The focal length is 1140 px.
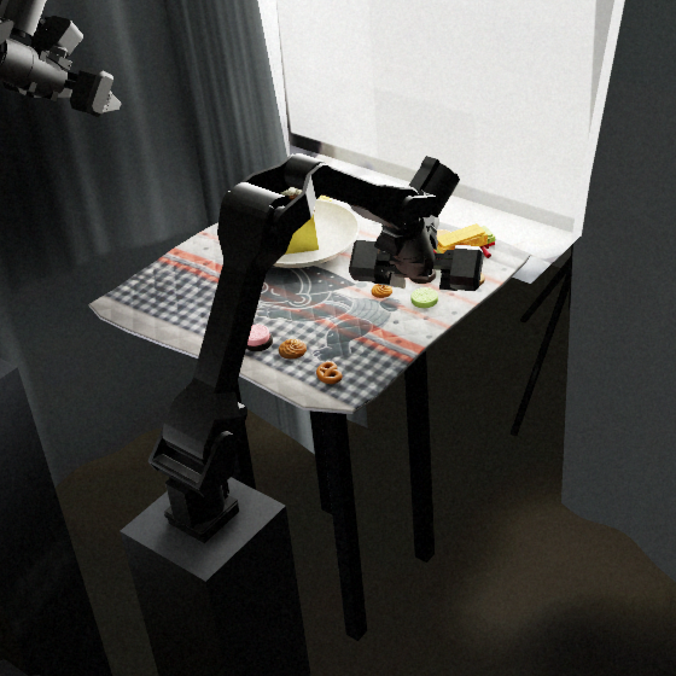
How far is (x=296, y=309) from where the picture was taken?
67.15 inches

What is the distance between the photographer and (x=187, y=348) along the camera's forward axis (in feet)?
5.415

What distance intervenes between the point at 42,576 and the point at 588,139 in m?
1.092

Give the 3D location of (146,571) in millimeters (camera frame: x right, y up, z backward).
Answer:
(-229, -279, -1389)

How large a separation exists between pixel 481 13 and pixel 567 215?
0.357 m

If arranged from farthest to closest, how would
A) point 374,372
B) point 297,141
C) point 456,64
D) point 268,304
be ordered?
point 297,141 > point 456,64 > point 268,304 > point 374,372

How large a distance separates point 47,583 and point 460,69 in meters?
1.060

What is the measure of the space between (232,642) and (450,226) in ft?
2.580

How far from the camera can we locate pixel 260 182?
1307 millimetres

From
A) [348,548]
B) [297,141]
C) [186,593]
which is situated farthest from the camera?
[297,141]

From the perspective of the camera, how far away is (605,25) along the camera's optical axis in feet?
5.332

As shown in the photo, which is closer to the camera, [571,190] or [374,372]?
[374,372]

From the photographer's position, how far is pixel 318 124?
6.934ft

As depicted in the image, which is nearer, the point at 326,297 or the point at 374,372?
the point at 374,372

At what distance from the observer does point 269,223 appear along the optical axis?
1.236 metres

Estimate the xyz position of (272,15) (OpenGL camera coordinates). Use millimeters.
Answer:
(-111, 545, -1911)

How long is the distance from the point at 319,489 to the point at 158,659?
2.932ft

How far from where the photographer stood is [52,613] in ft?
6.196

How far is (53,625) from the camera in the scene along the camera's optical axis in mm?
1901

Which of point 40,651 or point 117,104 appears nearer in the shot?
point 117,104

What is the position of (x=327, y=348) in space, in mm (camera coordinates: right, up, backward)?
(-14, -14, -1624)

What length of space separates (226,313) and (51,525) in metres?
0.706

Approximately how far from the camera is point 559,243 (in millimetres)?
1845
